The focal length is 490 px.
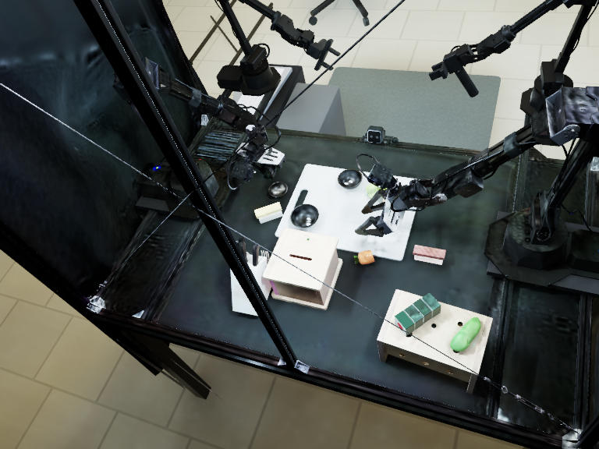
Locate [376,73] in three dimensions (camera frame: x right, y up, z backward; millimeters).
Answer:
(452, 888, -2882)

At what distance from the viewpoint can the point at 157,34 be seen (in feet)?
4.72

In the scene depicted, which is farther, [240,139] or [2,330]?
[2,330]

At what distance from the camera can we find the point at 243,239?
1.20 metres

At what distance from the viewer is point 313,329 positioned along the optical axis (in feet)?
3.91

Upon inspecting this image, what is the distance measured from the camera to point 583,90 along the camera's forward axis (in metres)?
0.85

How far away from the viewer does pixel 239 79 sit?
1754mm

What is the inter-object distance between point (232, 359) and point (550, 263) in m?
0.78

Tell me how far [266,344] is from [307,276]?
202 millimetres

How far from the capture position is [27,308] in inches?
92.76

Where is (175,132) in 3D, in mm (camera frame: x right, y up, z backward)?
(-138, 103, -543)

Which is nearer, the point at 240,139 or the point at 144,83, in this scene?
the point at 144,83

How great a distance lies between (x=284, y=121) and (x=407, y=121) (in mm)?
866

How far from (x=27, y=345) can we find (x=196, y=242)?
1338 mm

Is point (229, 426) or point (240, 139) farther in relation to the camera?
point (229, 426)

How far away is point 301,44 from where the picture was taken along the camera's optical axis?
1478 millimetres

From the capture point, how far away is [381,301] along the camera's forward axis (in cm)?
120.3
